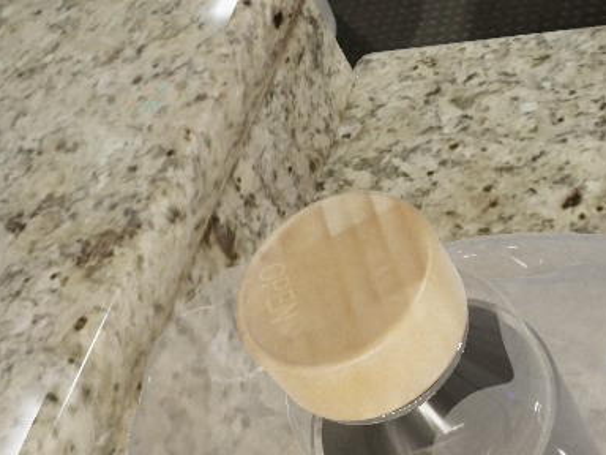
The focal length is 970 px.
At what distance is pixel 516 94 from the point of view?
554 millimetres

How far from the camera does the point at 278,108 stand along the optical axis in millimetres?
546

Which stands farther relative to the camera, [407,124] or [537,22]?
[537,22]

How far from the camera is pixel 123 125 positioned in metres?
0.497

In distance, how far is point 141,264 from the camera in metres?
0.435

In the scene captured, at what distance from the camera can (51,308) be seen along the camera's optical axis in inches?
17.09

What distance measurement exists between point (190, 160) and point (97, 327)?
96 millimetres

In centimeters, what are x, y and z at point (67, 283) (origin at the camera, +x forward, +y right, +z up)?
(44.0, -10.6, -2.5)

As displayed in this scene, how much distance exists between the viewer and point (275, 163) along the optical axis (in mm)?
542

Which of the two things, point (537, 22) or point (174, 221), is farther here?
point (537, 22)

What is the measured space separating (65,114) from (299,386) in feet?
1.169

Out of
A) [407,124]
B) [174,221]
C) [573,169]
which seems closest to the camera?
[174,221]

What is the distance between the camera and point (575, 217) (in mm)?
483

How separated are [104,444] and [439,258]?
24.7 centimetres

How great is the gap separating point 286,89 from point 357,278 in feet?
1.159

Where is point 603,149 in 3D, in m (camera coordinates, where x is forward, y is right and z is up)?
(0.502, 0.158, 0.041)

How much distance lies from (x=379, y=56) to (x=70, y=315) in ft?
0.971

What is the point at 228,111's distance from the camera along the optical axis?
0.489m

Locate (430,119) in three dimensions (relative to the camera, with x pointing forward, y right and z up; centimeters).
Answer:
(57.3, 7.6, 6.4)

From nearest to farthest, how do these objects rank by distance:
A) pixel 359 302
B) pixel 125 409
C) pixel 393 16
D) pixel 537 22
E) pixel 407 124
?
pixel 359 302, pixel 125 409, pixel 407 124, pixel 537 22, pixel 393 16

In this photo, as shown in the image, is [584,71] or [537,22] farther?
[537,22]

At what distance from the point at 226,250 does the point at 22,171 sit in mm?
116

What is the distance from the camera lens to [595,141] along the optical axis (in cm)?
50.7
